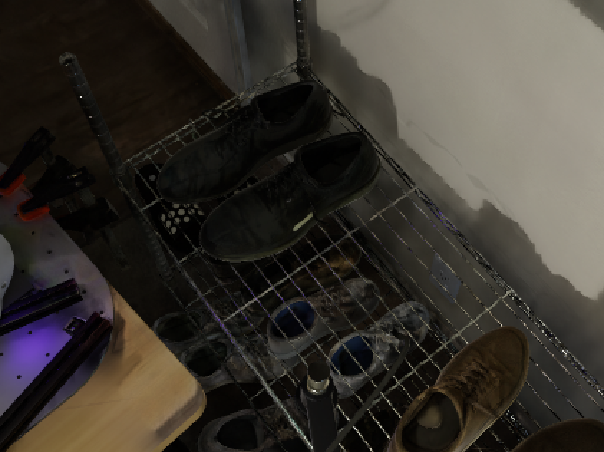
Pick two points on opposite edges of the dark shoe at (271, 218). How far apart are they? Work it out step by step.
Actual size ~ 30.1 cm
Opposite edges: (216, 258), (374, 145)
Size in the image = sqrt((374 - 216)**2 + (258 - 145)**2) = 194 px
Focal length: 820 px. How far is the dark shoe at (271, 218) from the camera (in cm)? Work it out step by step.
Distance from the camera = focal length * actual size / size in the image = 820 * 30.1 / 194 = 127.2 cm
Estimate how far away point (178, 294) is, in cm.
180.5
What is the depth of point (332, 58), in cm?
149.4
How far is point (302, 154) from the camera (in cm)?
132.1
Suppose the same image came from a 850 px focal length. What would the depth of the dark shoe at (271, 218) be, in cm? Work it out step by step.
Distance from the camera = focal length * actual size / size in the image = 850 * 30.1 / 194 = 131.9 cm
